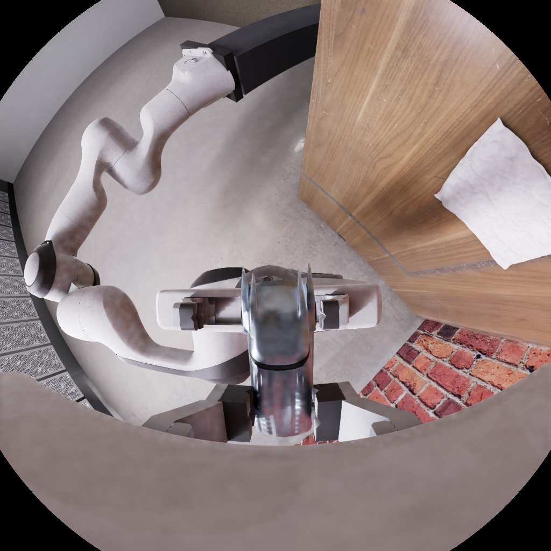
Tell me which of the white tissue at (516,225) and point (391,323) sits nearer to the lens. Answer: I'd say the white tissue at (516,225).
Looking at this photo, what's the depth of point (44,244)? Answer: Close to 28.8 centimetres.
Tell me the distance from the camera to point (480,357). Answer: Point (480,357) sits about 40.4 centimetres away.
Between point (283,203) and the white tissue at (516,225), what's the distance? Answer: I'd say 81.1 centimetres.
Point (336,398): more than 5.1 centimetres from the lens or not? Answer: yes
Estimate depth: point (283,203). Answer: Maybe 89.8 centimetres.
